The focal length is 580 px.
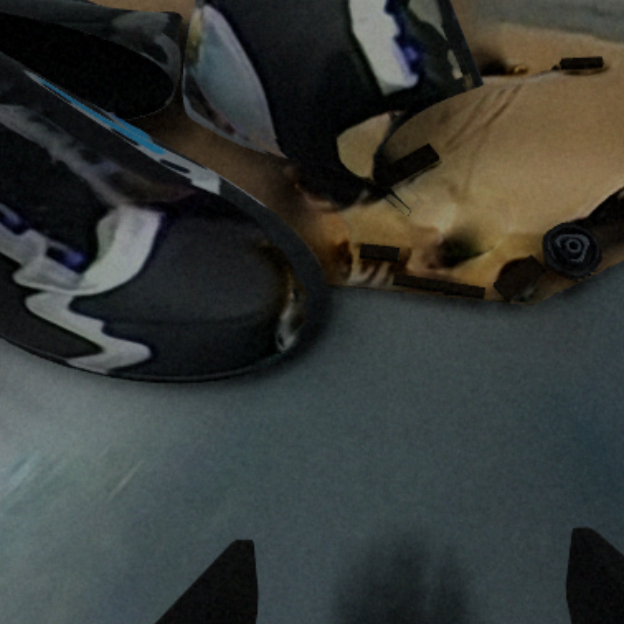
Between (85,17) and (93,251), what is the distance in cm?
13.2

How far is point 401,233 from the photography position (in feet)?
1.001

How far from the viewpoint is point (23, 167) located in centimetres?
25.2

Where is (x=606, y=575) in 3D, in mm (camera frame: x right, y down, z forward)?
(39, 35, 77)

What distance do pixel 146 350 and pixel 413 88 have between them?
17.6 centimetres

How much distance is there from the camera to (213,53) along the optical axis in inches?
11.17

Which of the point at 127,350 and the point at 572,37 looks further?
the point at 572,37

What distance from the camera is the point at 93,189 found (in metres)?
0.259

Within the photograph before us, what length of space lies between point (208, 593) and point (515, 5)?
393 mm

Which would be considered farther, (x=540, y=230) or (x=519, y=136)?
(x=519, y=136)

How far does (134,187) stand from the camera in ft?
0.869

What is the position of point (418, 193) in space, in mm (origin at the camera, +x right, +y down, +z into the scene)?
(60, -67, 312)

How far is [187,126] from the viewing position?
1.148ft

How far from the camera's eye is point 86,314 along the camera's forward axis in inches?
10.79

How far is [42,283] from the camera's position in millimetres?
272

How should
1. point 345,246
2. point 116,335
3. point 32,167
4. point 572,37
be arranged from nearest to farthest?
1. point 32,167
2. point 116,335
3. point 345,246
4. point 572,37

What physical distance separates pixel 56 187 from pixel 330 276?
130 millimetres
